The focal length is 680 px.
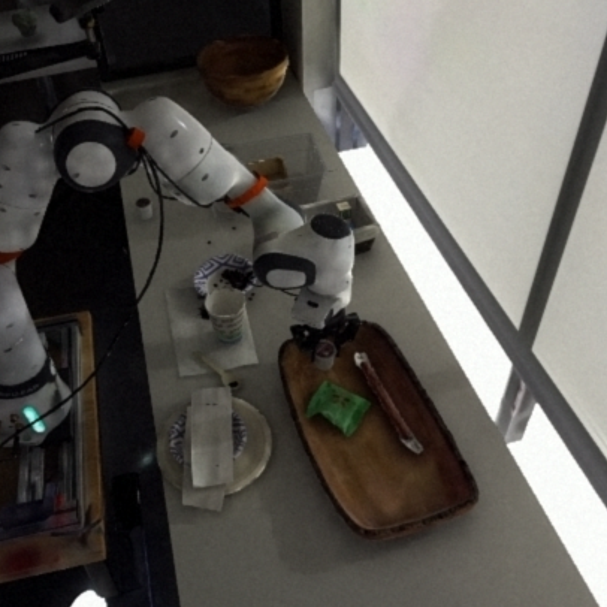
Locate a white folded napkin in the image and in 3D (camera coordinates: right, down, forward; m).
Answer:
[205,458], at (-0.184, 0.288, 1.277)

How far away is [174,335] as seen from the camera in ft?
5.045

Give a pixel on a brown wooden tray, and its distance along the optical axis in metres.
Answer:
(425,489), 1.263 metres

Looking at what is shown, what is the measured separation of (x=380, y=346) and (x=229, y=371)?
12.81 inches

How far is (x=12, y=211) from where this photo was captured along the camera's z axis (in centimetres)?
97.6

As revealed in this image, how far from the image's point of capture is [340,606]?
3.742ft

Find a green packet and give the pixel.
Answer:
(349, 414)

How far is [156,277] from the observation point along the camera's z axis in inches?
65.96

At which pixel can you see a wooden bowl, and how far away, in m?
(251, 76), 2.073 m

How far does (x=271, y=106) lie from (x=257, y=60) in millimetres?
206

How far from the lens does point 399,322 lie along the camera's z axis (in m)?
1.563

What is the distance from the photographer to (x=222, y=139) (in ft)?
6.884

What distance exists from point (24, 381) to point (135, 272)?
537 millimetres

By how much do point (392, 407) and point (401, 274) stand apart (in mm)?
414

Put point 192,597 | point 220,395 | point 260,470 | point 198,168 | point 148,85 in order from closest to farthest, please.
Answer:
point 198,168, point 192,597, point 260,470, point 220,395, point 148,85

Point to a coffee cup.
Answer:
[232, 326]

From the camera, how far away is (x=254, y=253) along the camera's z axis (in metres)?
1.197

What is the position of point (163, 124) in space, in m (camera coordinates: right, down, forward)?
(-0.205, -0.262, 0.977)

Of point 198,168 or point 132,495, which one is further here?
point 132,495

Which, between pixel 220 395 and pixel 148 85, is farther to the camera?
pixel 148 85

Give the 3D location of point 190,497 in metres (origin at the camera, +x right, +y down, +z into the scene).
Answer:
(-0.205, 0.349, 1.237)

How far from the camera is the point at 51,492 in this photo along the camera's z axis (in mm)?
1134
